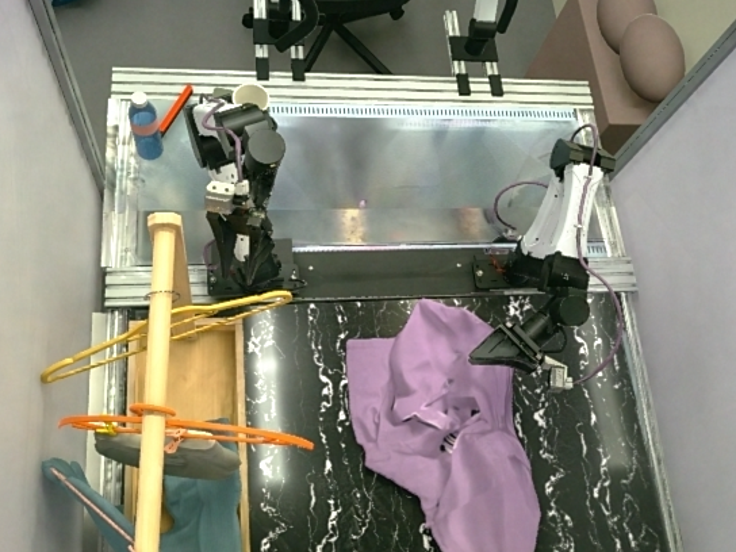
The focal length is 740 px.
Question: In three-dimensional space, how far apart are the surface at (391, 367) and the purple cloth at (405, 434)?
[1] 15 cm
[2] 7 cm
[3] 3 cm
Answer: 1

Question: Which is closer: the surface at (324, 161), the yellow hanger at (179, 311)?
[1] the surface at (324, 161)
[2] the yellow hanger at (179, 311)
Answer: 2

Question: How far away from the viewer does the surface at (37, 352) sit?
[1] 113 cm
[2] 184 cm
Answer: 1

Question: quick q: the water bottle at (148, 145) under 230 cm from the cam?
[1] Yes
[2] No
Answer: 1

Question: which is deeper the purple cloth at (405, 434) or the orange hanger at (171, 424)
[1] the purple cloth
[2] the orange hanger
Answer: 1

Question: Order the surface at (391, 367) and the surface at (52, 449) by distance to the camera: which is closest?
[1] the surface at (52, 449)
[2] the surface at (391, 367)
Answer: 1

